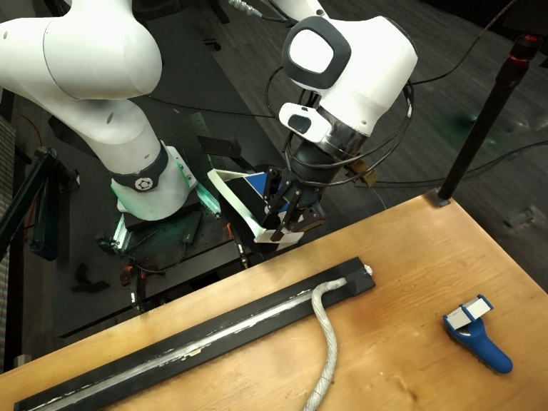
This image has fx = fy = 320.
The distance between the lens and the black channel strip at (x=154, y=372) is fifty-seven centimetres.
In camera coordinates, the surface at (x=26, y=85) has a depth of forty-six centimetres.
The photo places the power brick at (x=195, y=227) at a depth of seventy-two centimetres.
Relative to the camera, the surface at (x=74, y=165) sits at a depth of ninety centimetres.
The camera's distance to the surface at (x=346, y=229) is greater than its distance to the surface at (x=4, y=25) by twenty-eight centimetres.
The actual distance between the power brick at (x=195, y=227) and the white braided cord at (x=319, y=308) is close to thirty-two centimetres.
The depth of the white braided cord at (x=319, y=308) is fifty-eight centimetres.
